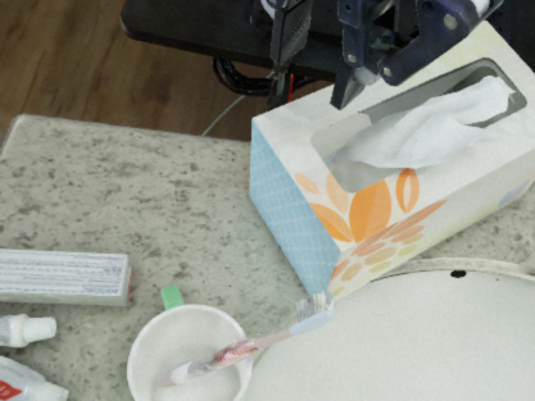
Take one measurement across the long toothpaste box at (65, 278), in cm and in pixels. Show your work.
Actual span ~ 3.8 cm
Edges: (65, 303), (67, 252)
Span in the image = sqrt((67 - 65)**2 + (303 - 252)**2) = 51 px
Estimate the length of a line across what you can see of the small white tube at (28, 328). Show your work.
Actual span ~ 1.9 cm
Edges: (28, 316), (28, 343)
Span in the image = 343 - 316 = 27 px
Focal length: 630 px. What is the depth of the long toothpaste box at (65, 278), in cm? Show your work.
Distance = focal length * actual span / span in the image = 630 * 3.8 / 51 = 46.9 cm
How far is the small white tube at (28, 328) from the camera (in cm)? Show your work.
Distance = focal length * actual span / span in the image = 630 * 1.9 / 27 = 44.3 cm
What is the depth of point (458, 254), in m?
0.551
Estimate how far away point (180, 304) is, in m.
0.420
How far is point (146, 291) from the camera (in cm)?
49.7
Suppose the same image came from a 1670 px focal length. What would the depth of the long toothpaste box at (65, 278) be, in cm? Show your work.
Distance = focal length * actual span / span in the image = 1670 * 3.8 / 51 = 124.4 cm
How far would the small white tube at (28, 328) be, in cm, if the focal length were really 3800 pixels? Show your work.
Distance = focal length * actual span / span in the image = 3800 * 1.9 / 27 = 267.4 cm
